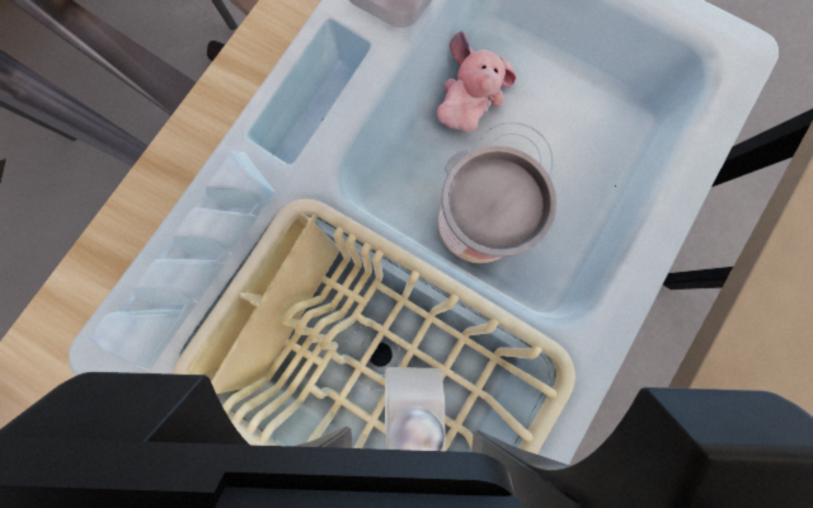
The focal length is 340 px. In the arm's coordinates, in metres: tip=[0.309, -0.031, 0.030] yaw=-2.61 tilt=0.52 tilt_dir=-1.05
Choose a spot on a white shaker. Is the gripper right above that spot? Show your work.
White shaker: at (413, 405)
Spot straight below the gripper: (411, 426)
Gap right in the picture ~ 0.001 m
Gap up in the picture ~ 0.004 m
Picture right, in the arm's axes = (cos(yaw), sin(yaw)) = (cos(-2.61), sin(-2.61)) = (-0.862, -0.507)
Picture up, in the arm's axes = (-sin(yaw), cos(yaw)) = (0.507, -0.862)
Move = gap right * picture right + gap up * picture up = 0.001 * (-0.862, -0.507) + 0.004 * (0.507, -0.862) = (0.001, -0.004) m
Target = tip + move = (0.309, -0.031) + (0.001, -0.004) = (0.310, -0.035) m
Distance to move = sqrt(0.001**2 + (-0.004)**2) = 0.004 m
Lined up (within 0.02 m)? 0.004 < 0.02, so yes
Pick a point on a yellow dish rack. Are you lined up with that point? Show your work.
Yellow dish rack: at (285, 290)
Spot straight below the gripper: (411, 426)
Gap right in the picture ~ -0.075 m
Gap up in the picture ~ 0.062 m
Picture right, in the arm's axes = (cos(yaw), sin(yaw)) = (cos(-2.61), sin(-2.61)) = (-0.862, -0.507)
Picture up, in the arm's axes = (-sin(yaw), cos(yaw)) = (0.507, -0.862)
Move = gap right * picture right + gap up * picture up = -0.075 * (-0.862, -0.507) + 0.062 * (0.507, -0.862) = (0.096, -0.015) m
Target = tip + move = (0.309, -0.031) + (0.096, -0.015) = (0.405, -0.046) m
Distance to move = sqrt(0.096**2 + (-0.015)**2) = 0.097 m
Lined up (within 0.02 m)? 0.097 >= 0.02, so no
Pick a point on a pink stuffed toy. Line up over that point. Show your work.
Pink stuffed toy: at (475, 79)
Spot straight below the gripper: (411, 426)
Gap right in the picture ~ 0.040 m
Gap up in the picture ~ 0.208 m
Picture right, in the arm's axes = (cos(yaw), sin(yaw)) = (cos(-2.61), sin(-2.61)) = (-0.862, -0.507)
Picture up, in the arm's axes = (-sin(yaw), cos(yaw)) = (0.507, -0.862)
Move = gap right * picture right + gap up * picture up = 0.040 * (-0.862, -0.507) + 0.208 * (0.507, -0.862) = (0.071, -0.200) m
Target = tip + move = (0.309, -0.031) + (0.071, -0.200) = (0.380, -0.231) m
Distance to move = sqrt(0.071**2 + (-0.200)**2) = 0.212 m
Lined up before the move (within 0.02 m)? 0.212 >= 0.02, so no
